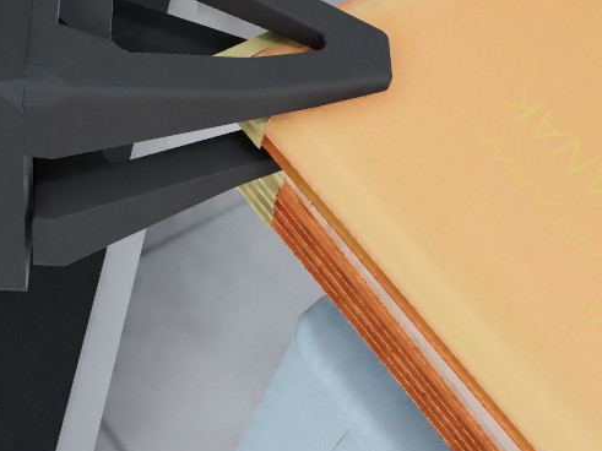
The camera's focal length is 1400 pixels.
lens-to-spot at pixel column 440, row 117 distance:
29.5 cm.
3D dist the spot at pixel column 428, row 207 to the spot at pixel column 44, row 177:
8.0 cm.
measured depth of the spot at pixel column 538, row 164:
29.1 cm.
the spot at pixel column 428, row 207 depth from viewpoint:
28.1 cm.
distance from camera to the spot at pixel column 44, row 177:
29.2 cm.
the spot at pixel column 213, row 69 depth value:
27.7 cm.
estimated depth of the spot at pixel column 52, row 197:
28.9 cm.
